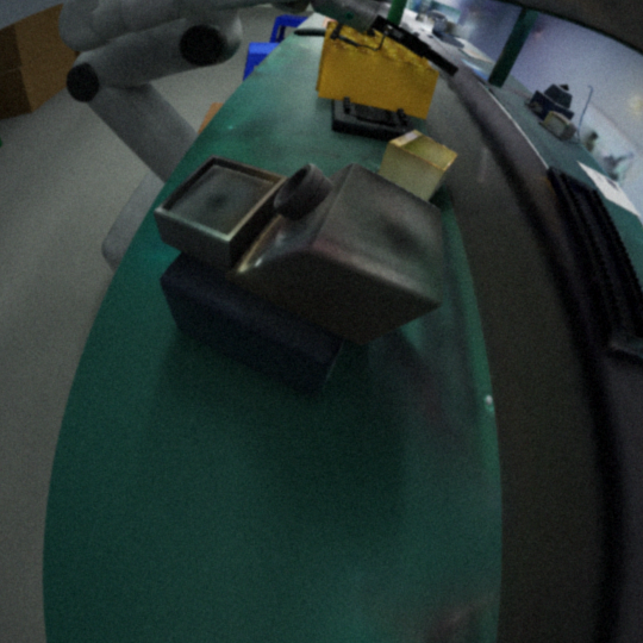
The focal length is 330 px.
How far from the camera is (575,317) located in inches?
14.85

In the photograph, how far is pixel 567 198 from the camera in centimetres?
51.0

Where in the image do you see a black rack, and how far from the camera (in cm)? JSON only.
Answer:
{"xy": [613, 279], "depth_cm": 43.3}

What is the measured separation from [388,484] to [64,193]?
1.976m

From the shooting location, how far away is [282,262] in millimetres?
163

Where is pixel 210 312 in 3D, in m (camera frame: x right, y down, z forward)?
(-0.074, -0.006, 0.210)

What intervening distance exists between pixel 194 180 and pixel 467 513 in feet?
1.166

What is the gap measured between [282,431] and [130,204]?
1.075 meters

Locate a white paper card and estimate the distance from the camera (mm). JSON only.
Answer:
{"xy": [606, 188], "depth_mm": 656}

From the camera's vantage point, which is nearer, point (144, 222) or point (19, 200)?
point (144, 222)

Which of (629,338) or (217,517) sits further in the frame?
(629,338)

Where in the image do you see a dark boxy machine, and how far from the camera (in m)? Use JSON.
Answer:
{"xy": [366, 225], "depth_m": 0.162}

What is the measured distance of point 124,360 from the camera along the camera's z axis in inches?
10.12

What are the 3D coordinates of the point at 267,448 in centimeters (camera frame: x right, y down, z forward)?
(-4.4, 10.0, 24.4)

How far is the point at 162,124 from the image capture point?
681 millimetres

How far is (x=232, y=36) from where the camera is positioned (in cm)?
49.9

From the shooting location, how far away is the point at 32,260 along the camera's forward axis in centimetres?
108.2

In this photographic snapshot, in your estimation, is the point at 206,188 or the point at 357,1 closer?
the point at 206,188

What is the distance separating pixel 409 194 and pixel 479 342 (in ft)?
0.683

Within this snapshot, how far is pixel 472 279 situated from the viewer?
371 mm
